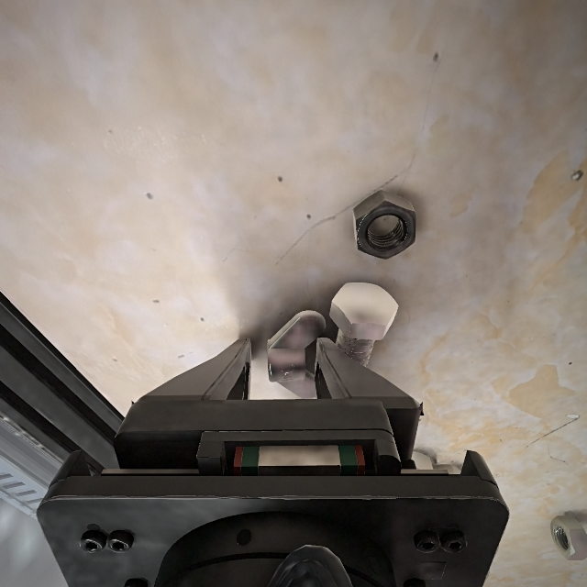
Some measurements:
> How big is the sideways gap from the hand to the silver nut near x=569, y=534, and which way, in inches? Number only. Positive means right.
7.6
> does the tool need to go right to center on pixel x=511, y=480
yes
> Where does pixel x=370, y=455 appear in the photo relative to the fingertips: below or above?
below
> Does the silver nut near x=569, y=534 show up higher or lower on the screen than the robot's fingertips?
lower
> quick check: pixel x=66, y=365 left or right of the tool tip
left
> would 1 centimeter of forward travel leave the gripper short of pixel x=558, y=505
yes
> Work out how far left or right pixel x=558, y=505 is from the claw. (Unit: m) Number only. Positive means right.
0.188
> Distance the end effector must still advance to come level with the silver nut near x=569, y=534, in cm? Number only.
1.1
